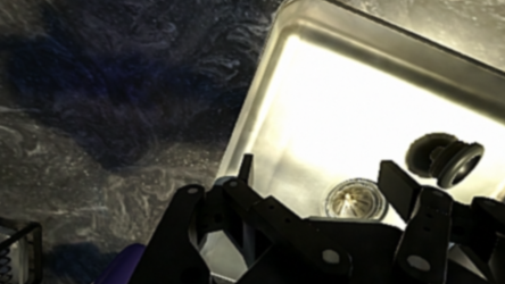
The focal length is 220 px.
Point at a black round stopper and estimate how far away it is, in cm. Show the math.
Position in the image: (455, 161)
Edge pixels: (440, 146), (469, 174)
Size in the image = sqrt((469 - 440)^2 + (174 - 146)^2) = 40 px
Actual size ≈ 6.4 cm
Depth = focal length * actual size / size in the image = 220 * 6.4 / 40 = 35.2 cm
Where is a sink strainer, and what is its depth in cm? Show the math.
Position in the image: (355, 200)
Edge pixels: (332, 201), (379, 201)
Size in the image = 379 - 332 = 47 px
Actual size ≈ 9.1 cm
Depth = focal length * actual size / size in the image = 220 * 9.1 / 47 = 42.6 cm
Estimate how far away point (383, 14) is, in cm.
20.6
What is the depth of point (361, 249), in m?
0.077
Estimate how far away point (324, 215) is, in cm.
44.2
